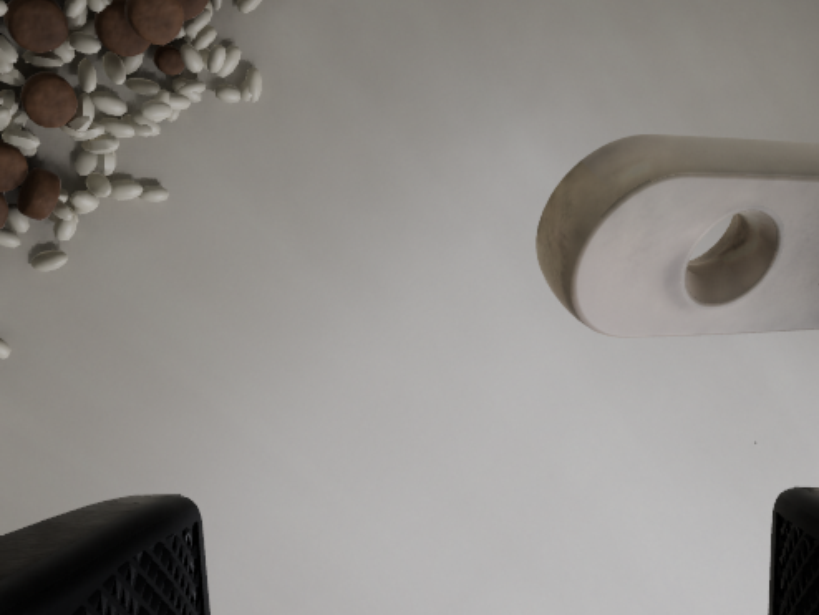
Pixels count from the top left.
The three-part move needed to put the fingertips on the paint brush at x=627, y=236 is 1.4 centimetres to the right, 2.4 centimetres up and 4.6 centimetres forward.
To be aimed dead at the bean at x=148, y=5, I should move in my camera view up.
Relative to the end effector, the bean at x=148, y=5 falls on the left.
The straight-line distance between the gripper tips and the point at x=411, y=400 is 12.8 centimetres.
In the pointing direction, the distance still to close between the jaws and the bean at x=148, y=5 is 7.8 centimetres.
